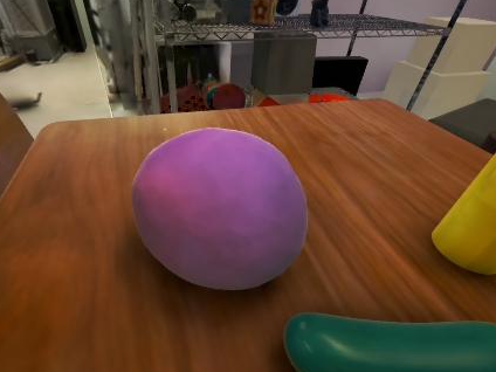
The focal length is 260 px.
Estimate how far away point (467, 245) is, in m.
0.11
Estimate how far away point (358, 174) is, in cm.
17.5
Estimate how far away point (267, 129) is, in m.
0.22
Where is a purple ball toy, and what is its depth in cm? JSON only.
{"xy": [213, 185], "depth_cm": 7.6}
